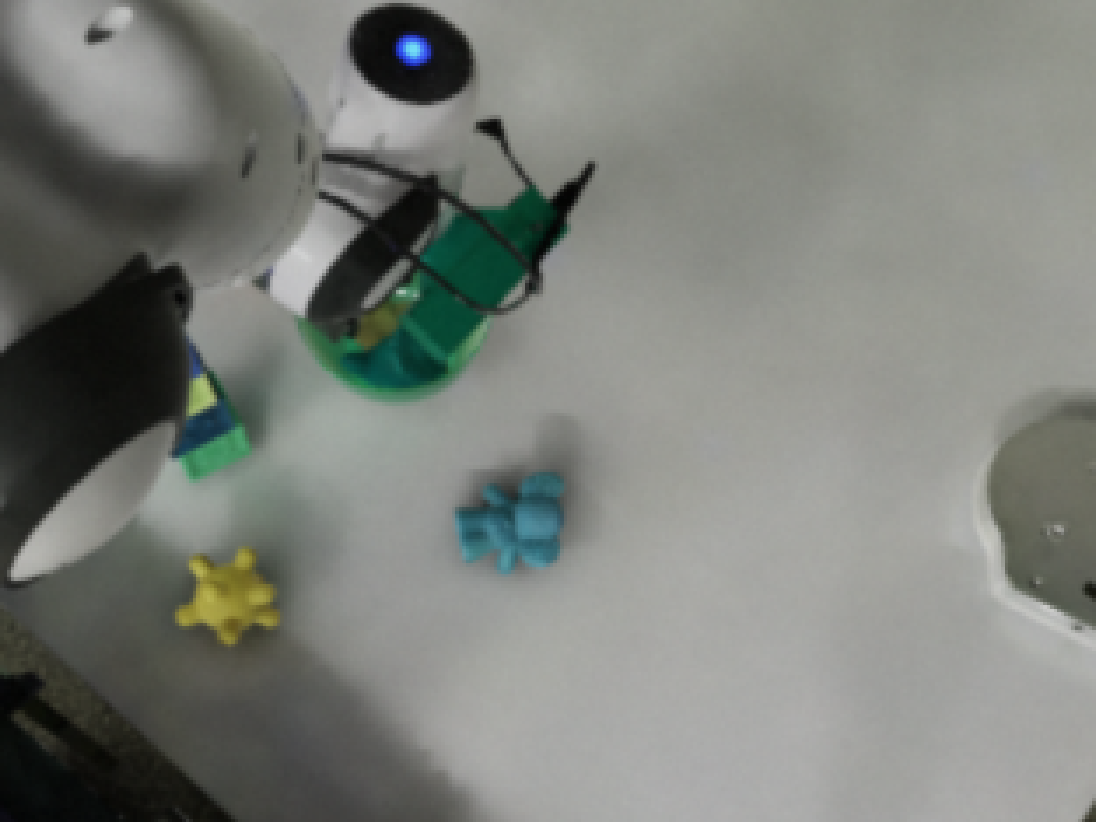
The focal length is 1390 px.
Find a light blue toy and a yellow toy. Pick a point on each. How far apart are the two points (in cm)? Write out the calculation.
Light blue toy: at (512, 519), depth ≈ 105.4 cm
Yellow toy: at (239, 606), depth ≈ 100.5 cm
Gap in the image plane ≈ 20.7 cm
Depth gap = 105.4 − 100.5 = 4.9 cm
Total distance = √(gap in the image plane² + depth gap²) = √(20.7² + 4.9²) = 21.3 cm
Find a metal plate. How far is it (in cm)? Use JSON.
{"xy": [1090, 505], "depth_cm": 107.7}
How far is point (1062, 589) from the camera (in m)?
1.051
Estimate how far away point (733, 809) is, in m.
1.008
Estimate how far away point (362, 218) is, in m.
0.740
